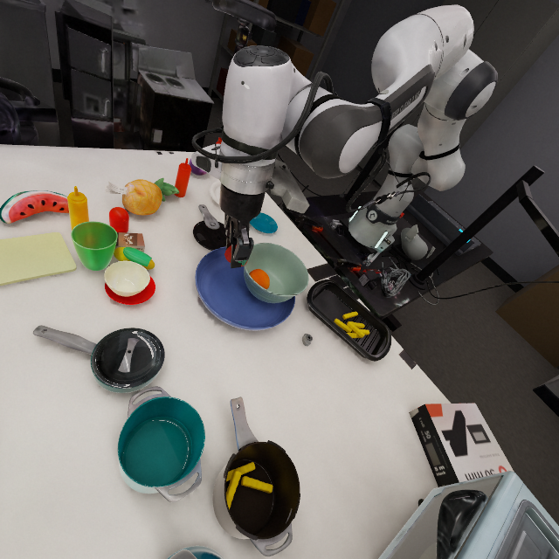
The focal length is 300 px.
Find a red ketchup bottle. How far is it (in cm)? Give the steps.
Location: (182, 180)
Endpoints: (178, 197), (187, 158)
Size in pixels = sqrt((187 - 178)^2 + (197 - 158)^2) = 40 px
Real size ≈ 11.6 cm
Depth = focal length * real size / size in pixels = 300 * 11.6 / 40 = 87.0 cm
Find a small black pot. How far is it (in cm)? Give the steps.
Location: (256, 515)
Endpoints: (221, 470), (299, 485)
Size in pixels = sqrt((299 - 221)^2 + (485 - 470)^2) = 79 px
Real size ≈ 11.8 cm
Depth = focal length * real size / size in pixels = 300 * 11.8 / 79 = 44.8 cm
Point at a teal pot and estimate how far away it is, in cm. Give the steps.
Location: (145, 465)
Endpoints: (120, 432), (201, 455)
Size in pixels = sqrt((201 - 120)^2 + (455 - 432)^2) = 84 px
Real size ≈ 11.5 cm
Depth = focal length * real size / size in pixels = 300 * 11.5 / 84 = 41.1 cm
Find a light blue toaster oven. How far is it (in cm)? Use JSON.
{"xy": [470, 509], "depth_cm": 41.1}
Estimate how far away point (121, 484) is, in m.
0.43
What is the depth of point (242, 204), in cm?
49.1
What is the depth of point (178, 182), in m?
0.85
